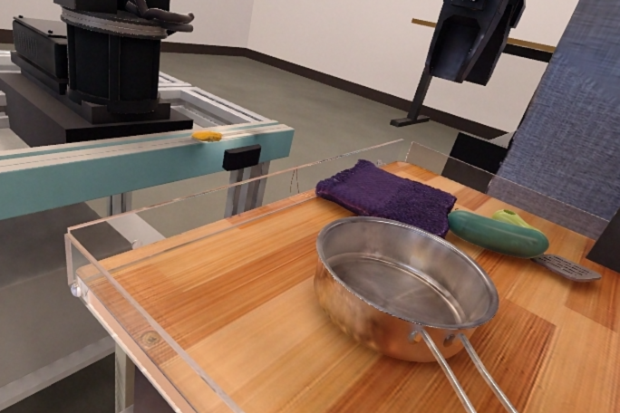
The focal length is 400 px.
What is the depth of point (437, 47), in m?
0.213
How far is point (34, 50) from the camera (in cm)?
41.9
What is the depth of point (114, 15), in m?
0.350
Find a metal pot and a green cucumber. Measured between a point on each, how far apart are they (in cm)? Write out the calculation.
Metal pot: at (439, 304), depth ≈ 23.8 cm
Green cucumber: at (499, 238), depth ≈ 30.0 cm
Difference across the image ≈ 8.1 cm
Depth difference = 30.0 − 23.8 = 6.2 cm
Total distance = √(difference across the image² + depth difference²) = √(8.1² + 6.2²) = 10.2 cm
